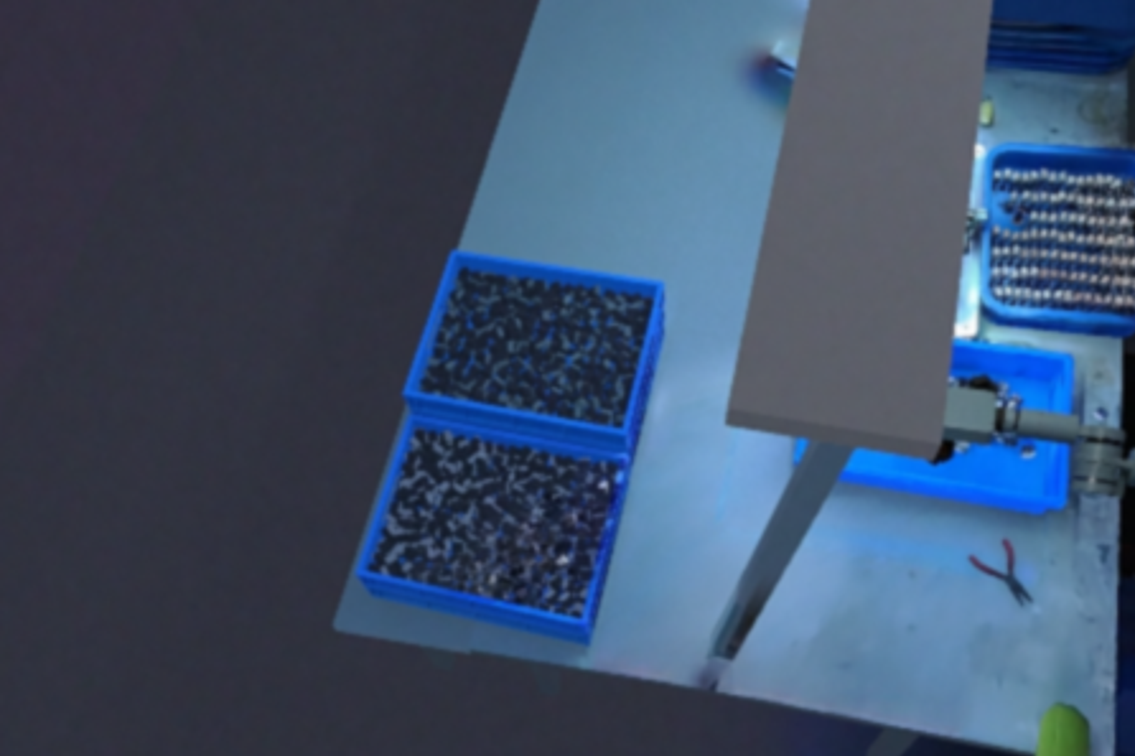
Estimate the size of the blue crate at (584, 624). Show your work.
Real span: about 40.9 cm
Opposite edges: (382, 494), (610, 546)
Span in the image = sqrt((610 - 382)^2 + (546 - 494)^2) = 234 px
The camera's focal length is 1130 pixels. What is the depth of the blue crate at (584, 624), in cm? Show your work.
Depth = focal length * real span / span in the image = 1130 * 40.9 / 234 = 197.5 cm
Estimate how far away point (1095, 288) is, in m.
2.09
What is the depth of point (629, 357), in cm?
199.3
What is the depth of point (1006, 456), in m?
1.97
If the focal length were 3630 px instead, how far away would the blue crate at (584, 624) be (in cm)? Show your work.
Depth = focal length * real span / span in the image = 3630 * 40.9 / 234 = 634.5 cm
